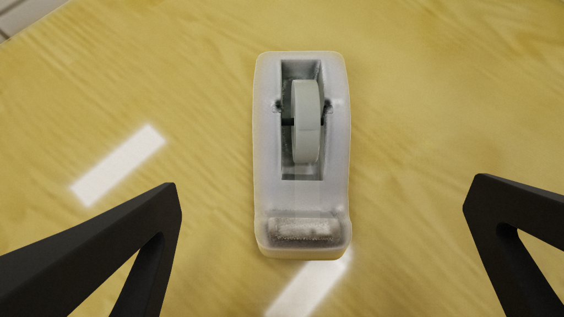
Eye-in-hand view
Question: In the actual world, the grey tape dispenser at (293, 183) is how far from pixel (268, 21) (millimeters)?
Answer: about 149 millimeters

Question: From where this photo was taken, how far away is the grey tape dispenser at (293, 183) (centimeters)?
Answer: about 16.8 centimeters

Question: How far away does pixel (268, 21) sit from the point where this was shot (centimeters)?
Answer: about 24.9 centimeters

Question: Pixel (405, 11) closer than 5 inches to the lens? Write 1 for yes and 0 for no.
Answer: 0

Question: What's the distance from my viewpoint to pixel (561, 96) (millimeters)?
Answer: about 221 millimeters

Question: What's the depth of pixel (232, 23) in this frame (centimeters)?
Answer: about 24.8 centimeters

